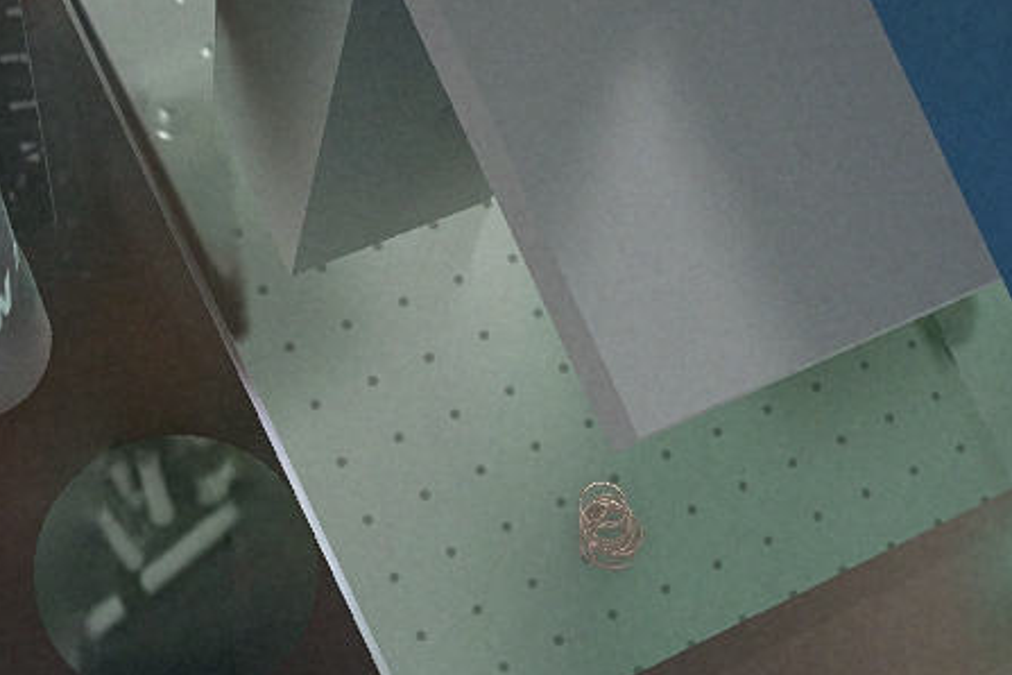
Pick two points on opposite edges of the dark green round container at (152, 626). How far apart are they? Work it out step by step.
True span ≈ 10.3 cm
Edges: (34, 573), (316, 573)
Apparent span = 316 - 34 = 282 px
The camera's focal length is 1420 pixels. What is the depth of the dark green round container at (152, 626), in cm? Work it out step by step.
Depth = focal length × true span / apparent span = 1420 × 10.3 / 282 = 51.9 cm
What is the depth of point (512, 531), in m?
0.562
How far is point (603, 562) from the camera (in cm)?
56.8
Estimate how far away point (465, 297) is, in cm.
57.0
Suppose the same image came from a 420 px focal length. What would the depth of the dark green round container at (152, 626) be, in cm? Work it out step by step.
Depth = focal length × true span / apparent span = 420 × 10.3 / 282 = 15.3 cm
